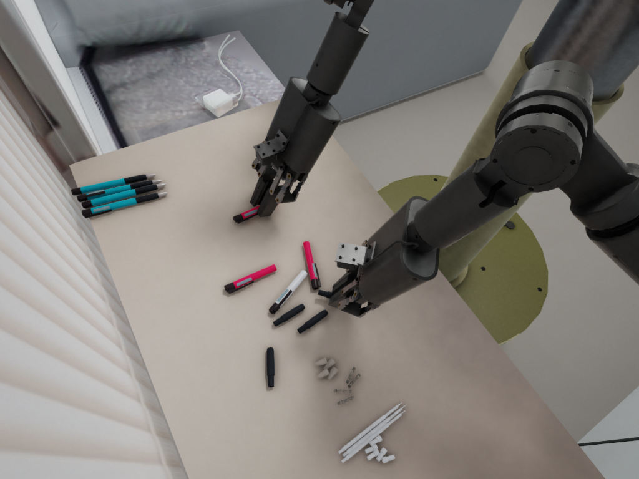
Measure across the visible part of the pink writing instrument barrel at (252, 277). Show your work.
Actual size: about 8.2 cm
Edge pixels: (225, 290), (276, 268)
Size in pixels = sqrt((276 - 225)^2 + (290 - 268)^2) = 56 px
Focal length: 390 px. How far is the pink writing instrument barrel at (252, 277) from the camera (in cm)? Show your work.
Depth = focal length * actual size / size in pixels = 390 * 8.2 / 56 = 57.1 cm
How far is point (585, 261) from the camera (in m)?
1.584
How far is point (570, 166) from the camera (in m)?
0.267
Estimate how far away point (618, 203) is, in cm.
28.9
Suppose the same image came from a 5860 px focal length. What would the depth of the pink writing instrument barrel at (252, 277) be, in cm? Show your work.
Depth = focal length * actual size / size in pixels = 5860 * 8.2 / 56 = 858.1 cm
